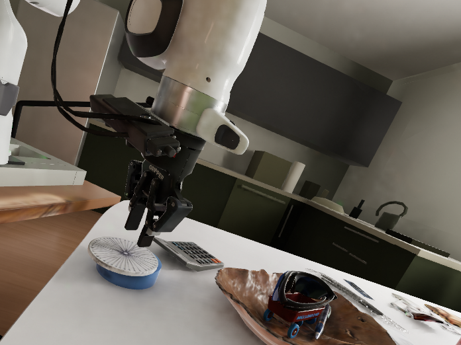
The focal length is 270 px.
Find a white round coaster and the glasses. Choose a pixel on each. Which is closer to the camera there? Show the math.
White round coaster: pixel (141, 260), depth ~ 39.3 cm
Glasses: pixel (311, 283), depth ~ 44.2 cm
Compare the depths: 39.3 < 44.2
Answer: white round coaster
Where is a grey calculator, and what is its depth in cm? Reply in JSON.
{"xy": [191, 256], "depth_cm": 53.3}
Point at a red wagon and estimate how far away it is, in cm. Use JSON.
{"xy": [291, 316], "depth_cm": 37.3}
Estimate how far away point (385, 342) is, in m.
0.417
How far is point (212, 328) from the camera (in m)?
0.364
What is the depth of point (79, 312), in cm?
29.8
